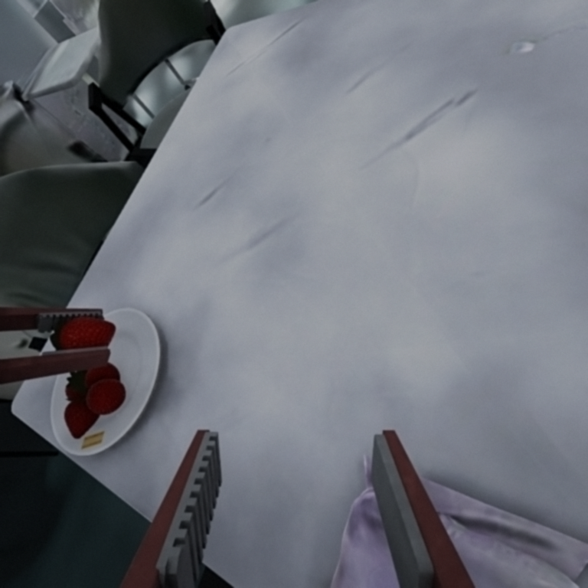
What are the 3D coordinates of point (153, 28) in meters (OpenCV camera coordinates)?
(-0.508, -0.959, 1.210)

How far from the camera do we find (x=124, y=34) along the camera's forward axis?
1.20 meters

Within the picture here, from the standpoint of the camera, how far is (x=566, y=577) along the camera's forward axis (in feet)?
0.51

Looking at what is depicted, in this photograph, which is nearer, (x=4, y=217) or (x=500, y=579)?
(x=500, y=579)

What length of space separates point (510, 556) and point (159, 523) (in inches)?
6.79

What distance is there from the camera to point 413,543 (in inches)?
2.89

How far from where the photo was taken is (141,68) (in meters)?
1.26

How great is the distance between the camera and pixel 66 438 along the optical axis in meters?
0.35

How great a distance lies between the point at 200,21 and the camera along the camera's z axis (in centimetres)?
114.1

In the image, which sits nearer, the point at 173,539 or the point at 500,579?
the point at 173,539

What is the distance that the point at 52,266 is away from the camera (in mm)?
849

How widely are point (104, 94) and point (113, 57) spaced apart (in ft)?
0.48

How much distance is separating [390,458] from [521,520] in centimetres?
14.2

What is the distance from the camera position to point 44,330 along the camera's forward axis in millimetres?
258

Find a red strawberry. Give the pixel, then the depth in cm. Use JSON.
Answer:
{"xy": [100, 329], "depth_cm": 25.6}

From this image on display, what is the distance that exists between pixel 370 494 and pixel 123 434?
24.1cm

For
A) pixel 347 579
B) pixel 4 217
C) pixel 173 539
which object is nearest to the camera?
pixel 173 539

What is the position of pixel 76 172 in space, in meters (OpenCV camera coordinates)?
(-0.541, -0.303, 0.834)
